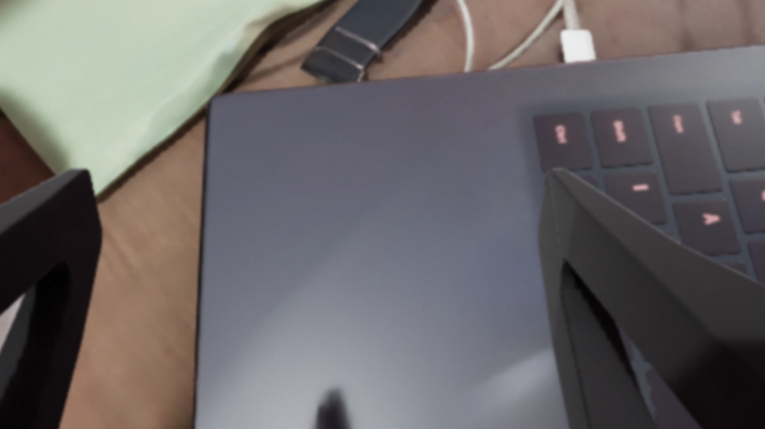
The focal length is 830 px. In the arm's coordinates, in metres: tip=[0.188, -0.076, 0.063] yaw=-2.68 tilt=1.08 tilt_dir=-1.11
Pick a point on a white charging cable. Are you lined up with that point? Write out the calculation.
White charging cable: at (575, 40)
Where the gripper would land, going straight down: (335, 366)
Error right in the picture ≈ 0.080 m
Error up in the picture ≈ 0.107 m
Picture right, in the arm's axes = (cos(yaw), sin(yaw)) = (cos(-2.68), sin(-2.68)) = (-0.895, -0.445)
Picture up, in the arm's axes = (-sin(yaw), cos(yaw)) = (0.445, -0.895)
Move = error right * picture right + error up * picture up = 0.080 * (-0.895, -0.445) + 0.107 * (0.445, -0.895) = (-0.024, -0.131) m
Goal = tip + move = (0.188, -0.076) + (-0.024, -0.131) = (0.164, -0.207) m
Distance to move = sqrt((-0.024)^2 + (-0.131)^2) = 0.133 m
Lined up (within 0.02 m)? 0.133 >= 0.02, so no
